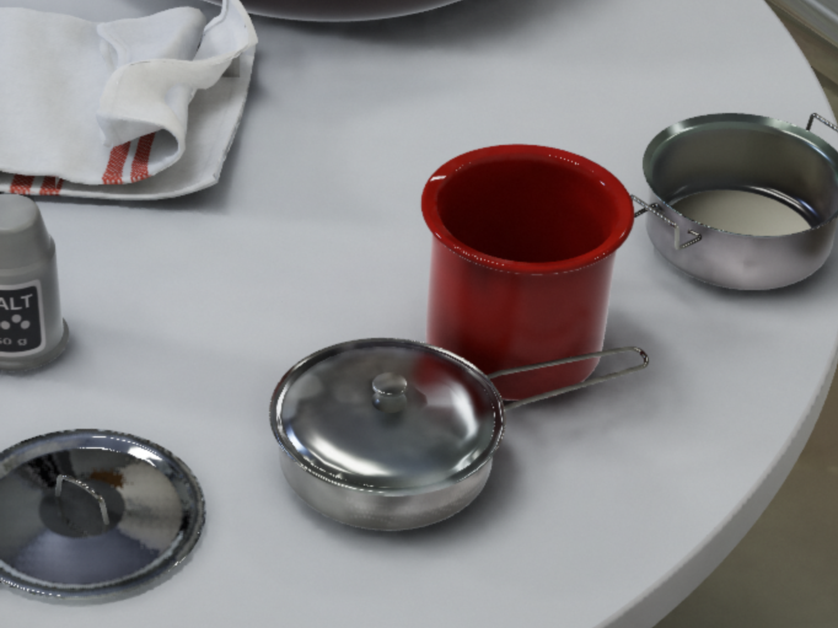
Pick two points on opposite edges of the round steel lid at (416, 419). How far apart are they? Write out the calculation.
Actual size ~ 9.6 cm
Opposite edges: (271, 411), (503, 425)
Size in the image = sqrt((503 - 271)**2 + (425 - 411)**2) = 232 px
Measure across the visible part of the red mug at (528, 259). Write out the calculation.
Actual size ~ 10.1 cm
Opposite edges: (524, 143), (532, 363)
Size in the image = sqrt((532 - 524)**2 + (363 - 143)**2) = 220 px
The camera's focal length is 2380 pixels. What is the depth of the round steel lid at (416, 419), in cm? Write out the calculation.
Distance from the camera = focal length * actual size / size in the image = 2380 * 9.6 / 232 = 98.5 cm
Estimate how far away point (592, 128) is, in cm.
121.0
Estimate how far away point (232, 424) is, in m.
1.019
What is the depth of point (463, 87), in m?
1.231
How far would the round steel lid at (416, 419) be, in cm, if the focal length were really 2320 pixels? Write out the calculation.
Distance from the camera = focal length * actual size / size in the image = 2320 * 9.6 / 232 = 96.0 cm
